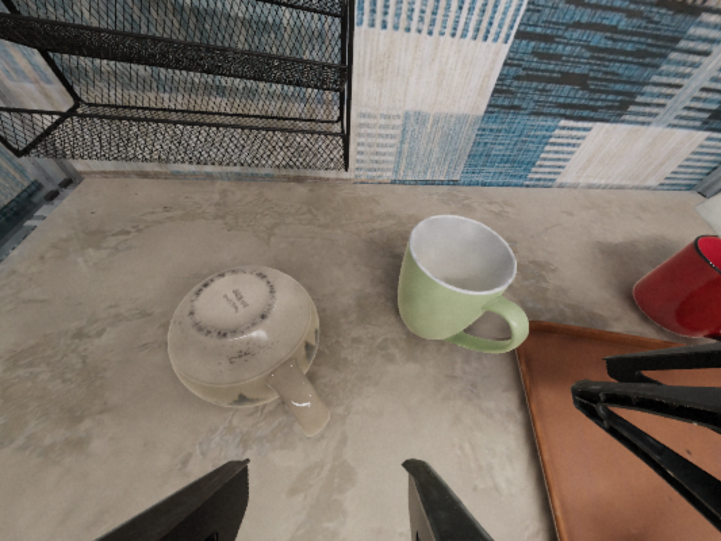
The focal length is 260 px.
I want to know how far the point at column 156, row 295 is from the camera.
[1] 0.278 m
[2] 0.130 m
[1]
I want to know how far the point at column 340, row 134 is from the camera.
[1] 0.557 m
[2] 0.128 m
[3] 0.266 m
[3]
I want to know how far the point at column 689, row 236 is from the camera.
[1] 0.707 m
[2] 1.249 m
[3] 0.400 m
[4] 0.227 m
[3]
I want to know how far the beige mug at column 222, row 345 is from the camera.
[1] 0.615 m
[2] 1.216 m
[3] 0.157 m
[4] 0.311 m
[3]
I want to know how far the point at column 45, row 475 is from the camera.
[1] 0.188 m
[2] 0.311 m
[1]
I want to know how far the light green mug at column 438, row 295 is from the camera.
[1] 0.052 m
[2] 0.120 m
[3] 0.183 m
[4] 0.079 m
[3]
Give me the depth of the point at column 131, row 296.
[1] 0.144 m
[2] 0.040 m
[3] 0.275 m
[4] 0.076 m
[3]
